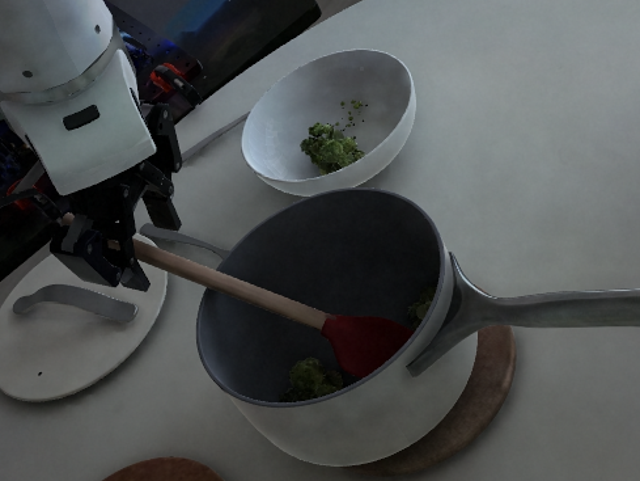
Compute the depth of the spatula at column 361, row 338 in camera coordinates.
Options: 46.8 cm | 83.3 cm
83.3 cm
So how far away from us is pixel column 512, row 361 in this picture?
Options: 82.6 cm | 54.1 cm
82.6 cm
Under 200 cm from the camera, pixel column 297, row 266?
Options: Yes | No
Yes
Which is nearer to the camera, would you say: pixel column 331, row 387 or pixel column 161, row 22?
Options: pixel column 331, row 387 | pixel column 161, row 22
pixel column 331, row 387
